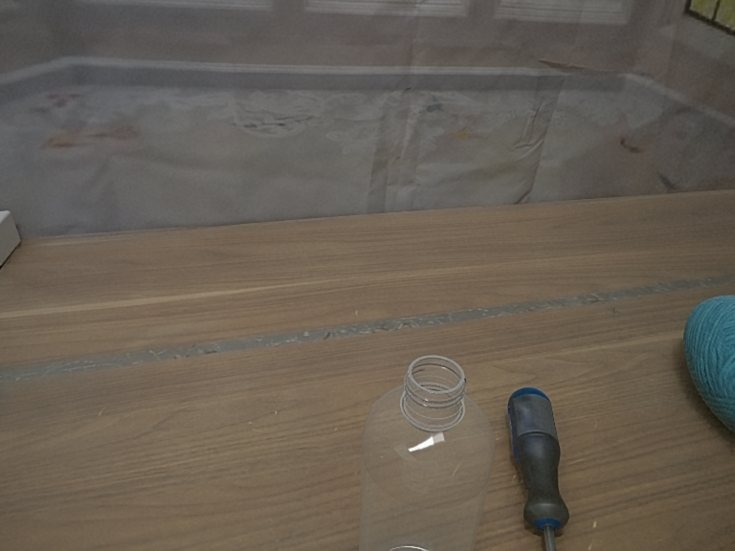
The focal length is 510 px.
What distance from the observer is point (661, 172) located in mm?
849

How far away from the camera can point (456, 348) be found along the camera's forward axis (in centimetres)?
50.1

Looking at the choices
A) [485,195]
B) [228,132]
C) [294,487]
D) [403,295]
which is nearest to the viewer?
[294,487]

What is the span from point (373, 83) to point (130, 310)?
1.299ft

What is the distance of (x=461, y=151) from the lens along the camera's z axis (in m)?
0.739

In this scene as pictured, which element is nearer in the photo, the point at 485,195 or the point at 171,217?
the point at 171,217

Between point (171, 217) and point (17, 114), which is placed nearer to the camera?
point (17, 114)

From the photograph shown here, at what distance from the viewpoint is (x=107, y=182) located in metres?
0.664

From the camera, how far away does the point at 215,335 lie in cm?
51.0

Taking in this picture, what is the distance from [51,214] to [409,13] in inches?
20.59

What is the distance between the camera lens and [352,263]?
2.095 ft

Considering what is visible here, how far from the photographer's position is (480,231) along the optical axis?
72.7cm

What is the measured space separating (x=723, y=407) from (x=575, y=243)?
33.8cm

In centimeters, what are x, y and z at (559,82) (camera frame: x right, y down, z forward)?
(26.9, -27.0, 71.6)

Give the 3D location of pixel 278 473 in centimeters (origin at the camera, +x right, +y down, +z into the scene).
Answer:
(-6.5, 14.5, 37.4)

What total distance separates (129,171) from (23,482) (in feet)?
1.369

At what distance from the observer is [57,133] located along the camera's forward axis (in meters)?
0.620
